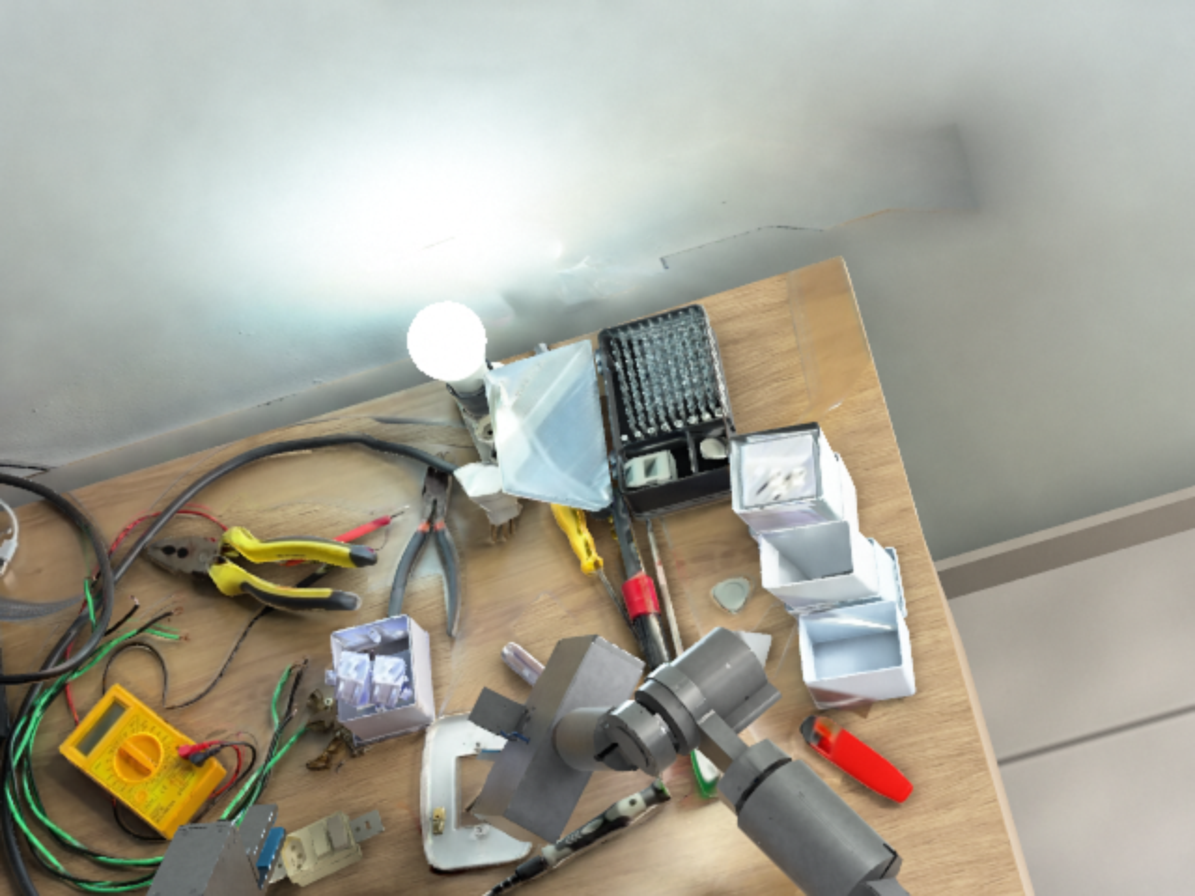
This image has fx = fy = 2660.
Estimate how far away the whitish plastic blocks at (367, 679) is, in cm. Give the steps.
Actual size ≈ 6.7 cm
Edge pixels: (324, 679), (406, 679)
Size in the image = 406 − 324 = 82 px
Depth = focal length × actual size ÷ size in the image = 2660 × 6.7 ÷ 82 = 217.3 cm
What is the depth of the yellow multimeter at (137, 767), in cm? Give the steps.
Actual size ≈ 7.2 cm
Edge pixels: (114, 797), (171, 725)
Size in the image = √((171 − 114)² + (797 − 725)²) = 92 px
Depth = focal length × actual size ÷ size in the image = 2660 × 7.2 ÷ 92 = 208.2 cm
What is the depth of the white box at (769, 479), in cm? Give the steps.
Actual size ≈ 8.5 cm
Edge pixels: (732, 485), (838, 469)
Size in the image = √((838 − 732)² + (485 − 469)²) = 107 px
Depth = focal length × actual size ÷ size in the image = 2660 × 8.5 ÷ 107 = 211.3 cm
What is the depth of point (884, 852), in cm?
165.2
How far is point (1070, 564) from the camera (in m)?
2.838
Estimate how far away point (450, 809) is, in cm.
206.1
